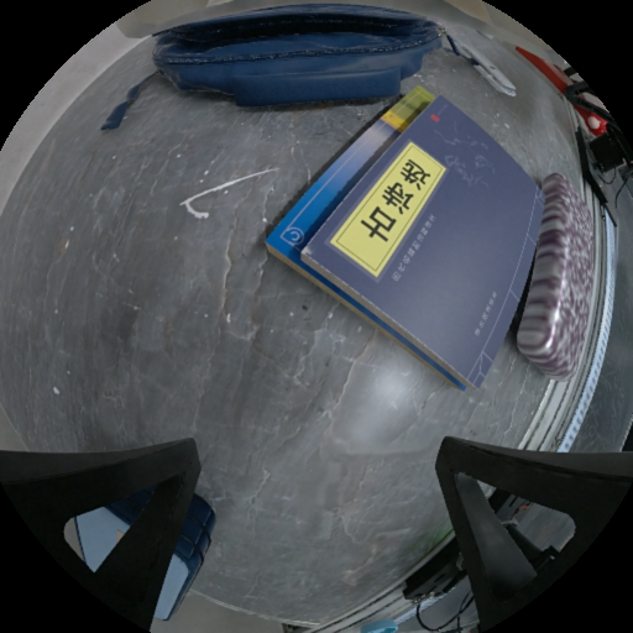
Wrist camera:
Which is nearer the gripper: the point at (x=58, y=280), or the dark blue book at pixel (x=465, y=242)?

the dark blue book at pixel (x=465, y=242)

Is the gripper currently to the right of the mottled purple-white box at pixel (x=537, y=335), so that it must move left? (Y/N)

N

Would the gripper still be short of the mottled purple-white box at pixel (x=537, y=335) after advancing 2 centimetres in the direction it points? (Y/N)

Y

Next target the point at (x=130, y=315): what gripper-frame move gets the fingertips there? I need it in cm.

left: 12.5 centimetres, up: 4.5 centimetres, forward: 6.5 centimetres

Estimate the camera's range to the point at (x=101, y=205). I need it in cm.

13.1 centimetres

What's the lateral misalignment of the point at (x=101, y=205) relative to the jaws? I need it in cm.

left: 17.4 centimetres

